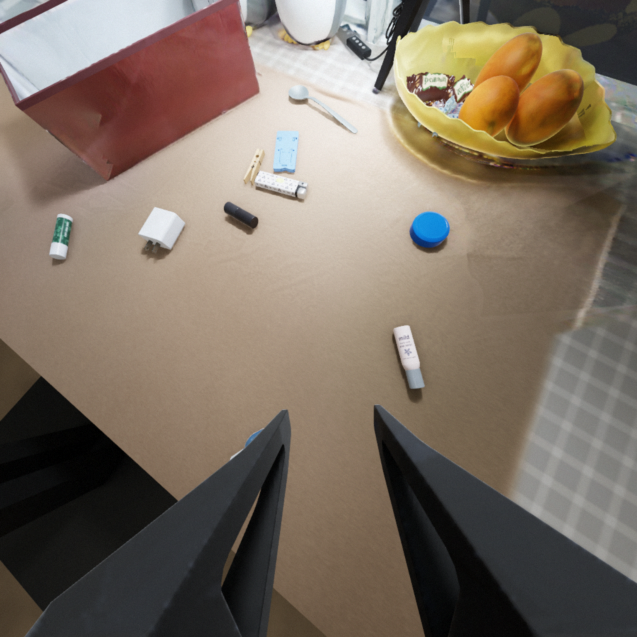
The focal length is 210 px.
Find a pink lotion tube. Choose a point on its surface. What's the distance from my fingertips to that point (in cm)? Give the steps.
Where the fingertips would meet: pixel (331, 419), depth ≈ 10.2 cm
Pink lotion tube: pixel (402, 336), depth ≈ 24.7 cm
Ahead = object depth - fingertip depth = 24.7 - 10.2 = 14.5 cm
Right of the fingertips ≈ 9.3 cm
Down from the fingertips ≈ -2.7 cm
Distance = sqrt(ahead^2 + right^2 + down^2) = sqrt(14.5^2 + 9.3^2 + (-2.7)^2) = 17.4 cm
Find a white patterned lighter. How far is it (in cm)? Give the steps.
Location: (298, 189)
Opposite edges: (255, 177), (307, 191)
Size in the image = sqrt((307 - 255)^2 + (191 - 177)^2) = 54 px
Real size ≈ 8.4 cm
Distance from the camera = focal length * real size / size in the image = 210 * 8.4 / 54 = 32.7 cm
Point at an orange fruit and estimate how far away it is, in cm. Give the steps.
Location: (543, 119)
Opposite edges: (526, 89), (563, 126)
Size in the image = sqrt((563 - 526)^2 + (126 - 89)^2) = 52 px
Real size ≈ 7.2 cm
Distance from the camera = focal length * real size / size in the image = 210 * 7.2 / 52 = 29.1 cm
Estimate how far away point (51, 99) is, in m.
0.255
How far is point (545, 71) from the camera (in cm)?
31.6
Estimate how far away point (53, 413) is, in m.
0.597
